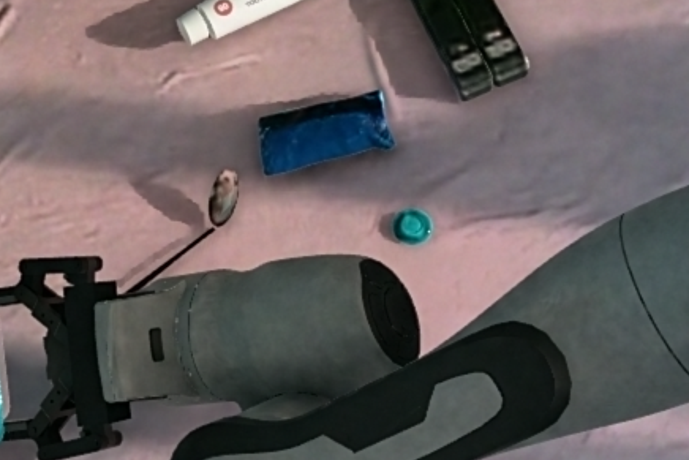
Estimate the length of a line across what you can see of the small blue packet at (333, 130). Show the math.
Physical span ~ 10.7 cm
Edge pixels: (259, 147), (385, 119)
Span in pixels = sqrt((385 - 259)**2 + (147 - 119)**2) = 129 px
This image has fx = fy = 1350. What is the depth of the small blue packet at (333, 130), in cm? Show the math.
Depth = focal length * physical span / span in pixels = 1350 * 10.7 / 129 = 112.0 cm
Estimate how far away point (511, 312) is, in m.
0.74
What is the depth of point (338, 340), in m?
0.82
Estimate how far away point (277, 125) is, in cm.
111.3
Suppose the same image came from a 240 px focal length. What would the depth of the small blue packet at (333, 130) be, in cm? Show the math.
Depth = focal length * physical span / span in pixels = 240 * 10.7 / 129 = 19.9 cm
